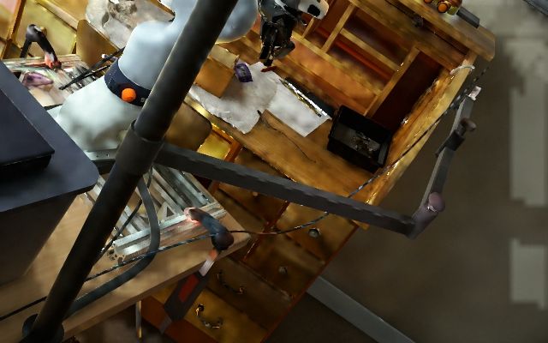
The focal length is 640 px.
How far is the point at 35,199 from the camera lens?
79.1 cm

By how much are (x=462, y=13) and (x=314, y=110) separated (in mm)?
491

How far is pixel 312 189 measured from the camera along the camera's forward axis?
81.7cm

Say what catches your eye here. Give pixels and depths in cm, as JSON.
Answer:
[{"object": "black tray", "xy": [349, 118], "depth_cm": 183.5}, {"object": "white paper", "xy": [282, 104], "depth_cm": 180.5}]

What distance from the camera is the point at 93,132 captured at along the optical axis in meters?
1.132

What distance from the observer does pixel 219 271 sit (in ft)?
5.917

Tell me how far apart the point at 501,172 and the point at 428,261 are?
425 mm

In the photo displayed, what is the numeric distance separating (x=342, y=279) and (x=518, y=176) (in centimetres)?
75.9

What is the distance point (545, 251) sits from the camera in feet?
6.945

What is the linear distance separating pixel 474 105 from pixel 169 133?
989 millimetres

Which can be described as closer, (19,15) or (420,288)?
(19,15)

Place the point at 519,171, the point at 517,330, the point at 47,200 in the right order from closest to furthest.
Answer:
the point at 47,200 < the point at 519,171 < the point at 517,330

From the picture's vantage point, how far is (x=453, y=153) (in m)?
1.096

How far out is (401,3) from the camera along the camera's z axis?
1659 mm

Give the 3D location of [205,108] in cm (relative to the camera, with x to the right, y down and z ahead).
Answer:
(-17.0, -15.6, 157.5)

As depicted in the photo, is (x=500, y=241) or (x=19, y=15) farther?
(x=500, y=241)

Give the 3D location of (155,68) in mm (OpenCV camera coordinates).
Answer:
(-210, -183, 1129)

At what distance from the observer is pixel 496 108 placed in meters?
1.968
